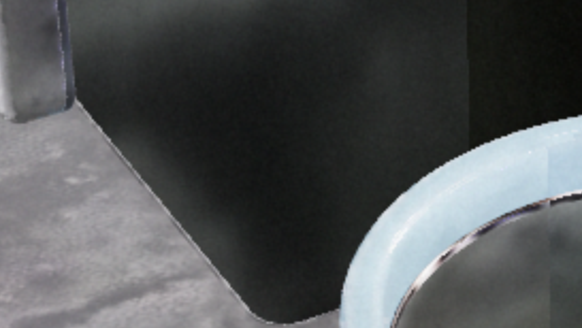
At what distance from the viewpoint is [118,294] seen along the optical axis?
53.2 cm

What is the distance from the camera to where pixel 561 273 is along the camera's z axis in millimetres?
427

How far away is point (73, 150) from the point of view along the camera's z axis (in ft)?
1.865

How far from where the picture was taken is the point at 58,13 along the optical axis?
1.012ft

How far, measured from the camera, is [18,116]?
1.026 ft

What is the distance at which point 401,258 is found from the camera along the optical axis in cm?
40.0

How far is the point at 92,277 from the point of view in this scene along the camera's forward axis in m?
0.536

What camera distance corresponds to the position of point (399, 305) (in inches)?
15.81
